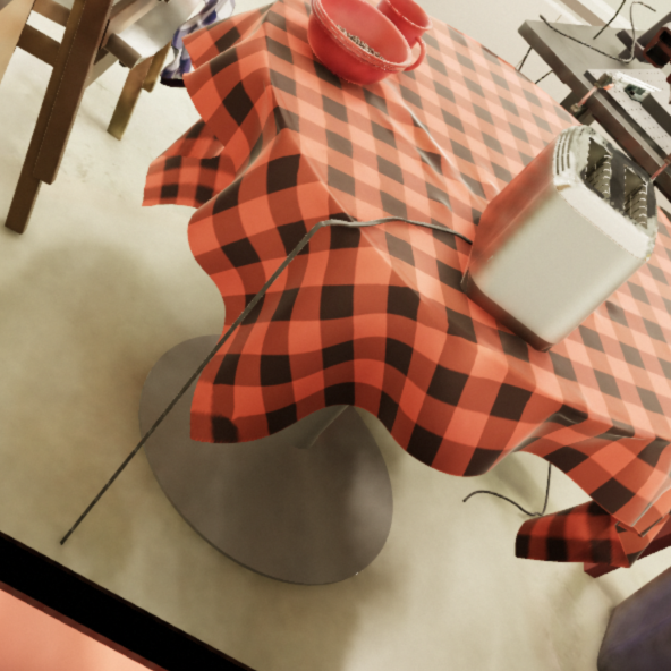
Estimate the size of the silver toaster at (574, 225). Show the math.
Actual size ≈ 27.2 cm
Edges: (487, 313), (636, 164)
Apparent size = √((636 − 487)² + (313 − 164)²) = 211 px
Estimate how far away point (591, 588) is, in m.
2.23
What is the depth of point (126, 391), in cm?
179.7
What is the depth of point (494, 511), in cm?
220.0
